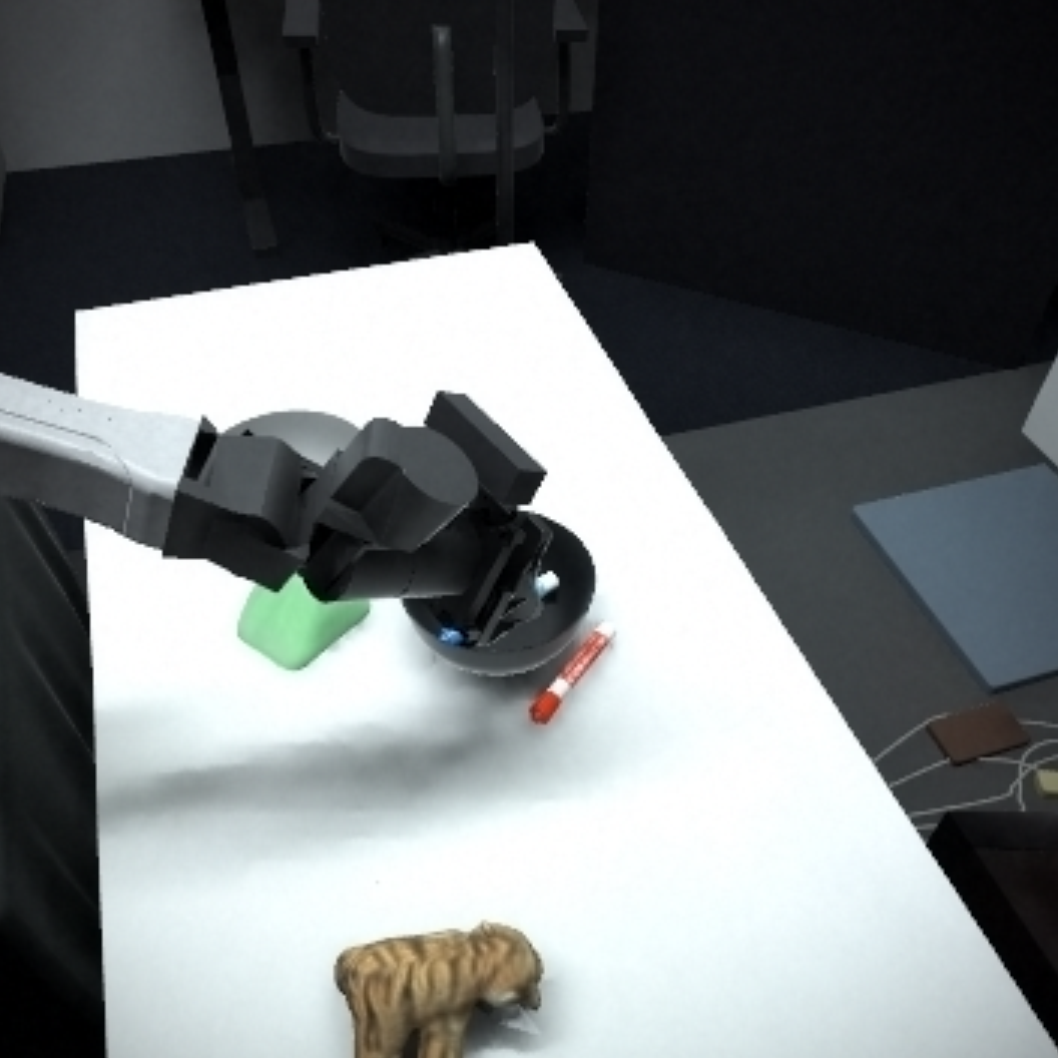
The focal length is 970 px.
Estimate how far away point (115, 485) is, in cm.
52.3
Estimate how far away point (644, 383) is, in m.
2.408
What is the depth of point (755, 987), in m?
0.678
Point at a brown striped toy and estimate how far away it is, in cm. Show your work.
Position in the image: (488, 957)
Opposite edges: (354, 1028), (540, 993)
Span in the image = √((540 - 354)² + (1028 - 993)²) = 189 px
True span ≈ 11.7 cm
Depth = focal length × true span / span in the image = 970 × 11.7 / 189 = 60.0 cm
